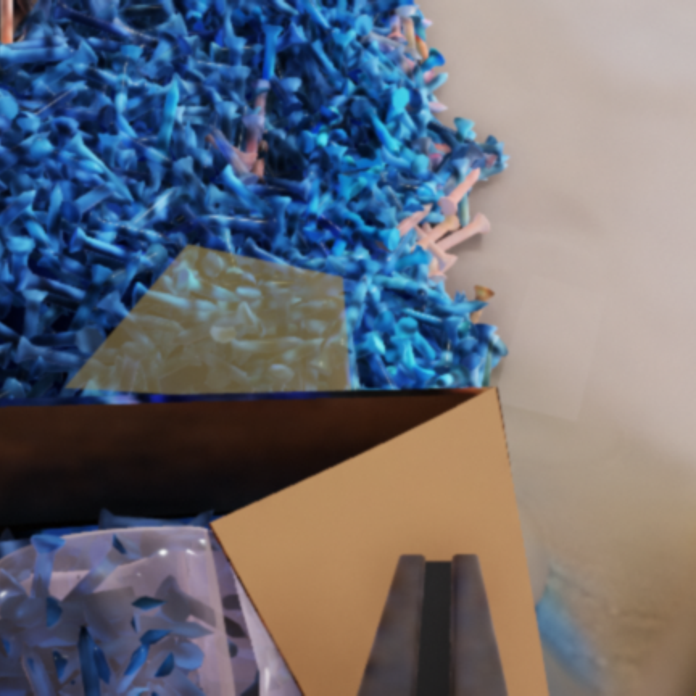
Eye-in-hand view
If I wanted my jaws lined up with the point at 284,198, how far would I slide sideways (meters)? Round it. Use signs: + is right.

-0.05

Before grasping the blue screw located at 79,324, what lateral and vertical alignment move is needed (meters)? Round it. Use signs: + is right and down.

-0.10, -0.02

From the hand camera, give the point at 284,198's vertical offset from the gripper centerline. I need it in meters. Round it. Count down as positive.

-0.05

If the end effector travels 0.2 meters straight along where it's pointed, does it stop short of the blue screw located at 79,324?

no

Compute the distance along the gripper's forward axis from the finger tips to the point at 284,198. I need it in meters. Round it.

0.16

